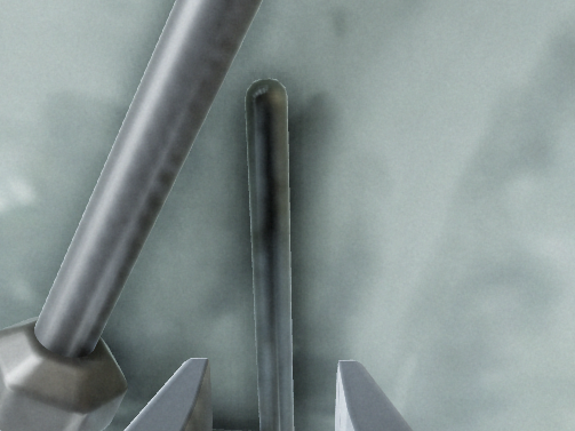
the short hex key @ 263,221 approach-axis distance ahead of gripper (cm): 0.7
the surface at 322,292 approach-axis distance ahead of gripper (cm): 1.3
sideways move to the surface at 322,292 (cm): right by 0.7
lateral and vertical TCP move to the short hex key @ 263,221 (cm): left by 0.1 and up by 2.5
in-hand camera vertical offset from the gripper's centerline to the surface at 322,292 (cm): up by 0.8
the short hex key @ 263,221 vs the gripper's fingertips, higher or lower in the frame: higher
